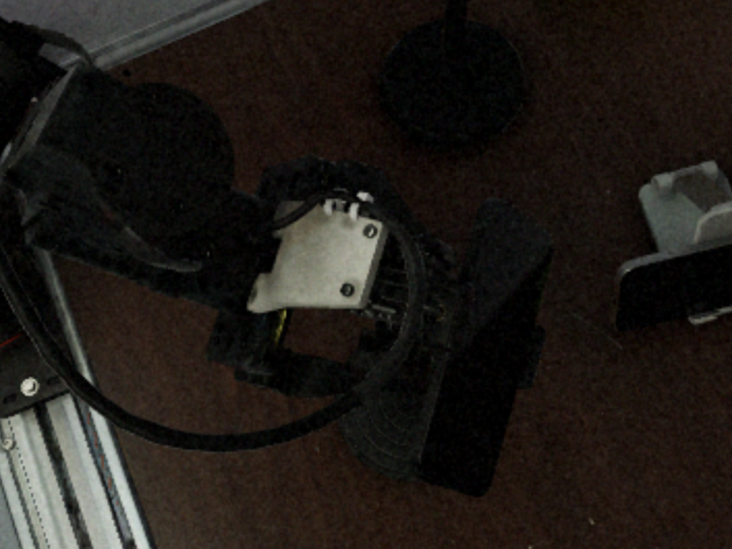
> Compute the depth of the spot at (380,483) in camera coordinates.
740 mm.
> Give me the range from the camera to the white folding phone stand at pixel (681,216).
785 mm.
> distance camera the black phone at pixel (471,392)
530 mm.
